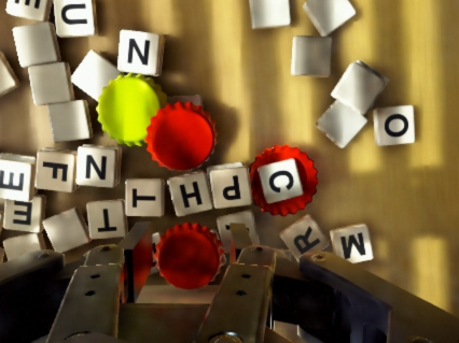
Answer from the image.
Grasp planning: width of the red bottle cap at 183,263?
Approximately 3.4 centimetres

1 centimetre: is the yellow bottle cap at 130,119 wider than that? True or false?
True

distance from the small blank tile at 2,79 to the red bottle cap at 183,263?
Approximately 12.4 centimetres

